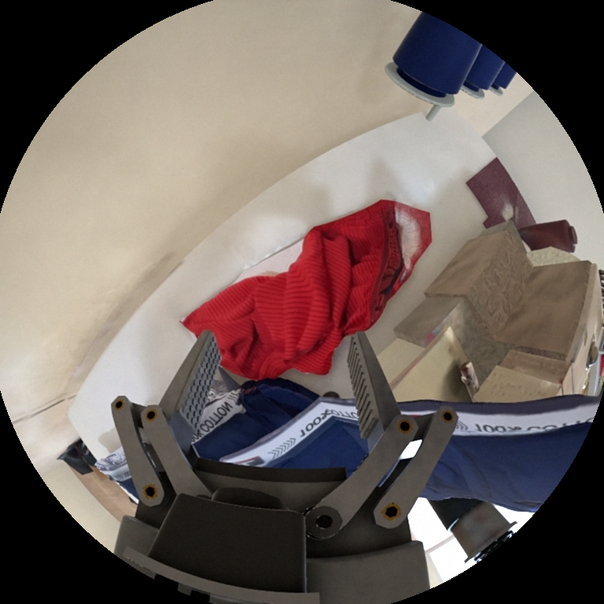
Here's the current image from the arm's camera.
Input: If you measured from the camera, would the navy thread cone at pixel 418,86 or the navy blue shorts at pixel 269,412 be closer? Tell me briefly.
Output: The navy thread cone is closer to the camera.
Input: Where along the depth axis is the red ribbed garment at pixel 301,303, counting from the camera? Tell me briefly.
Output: 23.2 centimeters or so.
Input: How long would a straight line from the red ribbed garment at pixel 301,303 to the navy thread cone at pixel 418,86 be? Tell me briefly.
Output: Best guess: 26.6 centimeters.
